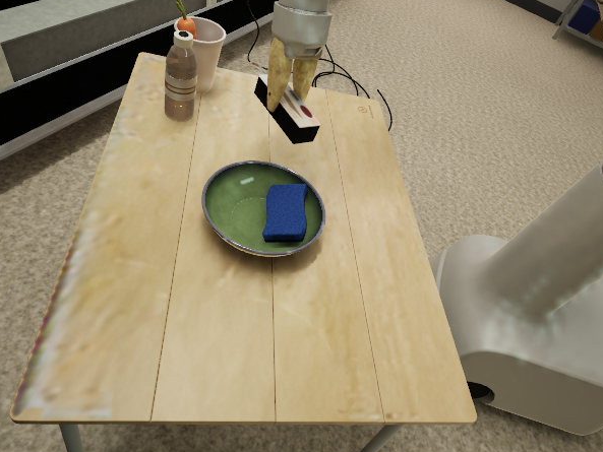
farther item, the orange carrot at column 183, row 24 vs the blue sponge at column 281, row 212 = The orange carrot.
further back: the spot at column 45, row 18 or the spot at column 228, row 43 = The spot at column 228, row 43.
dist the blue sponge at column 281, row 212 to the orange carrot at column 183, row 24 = 17 in.
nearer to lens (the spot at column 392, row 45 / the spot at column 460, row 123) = The spot at column 460, row 123.
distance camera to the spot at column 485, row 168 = 75 in.
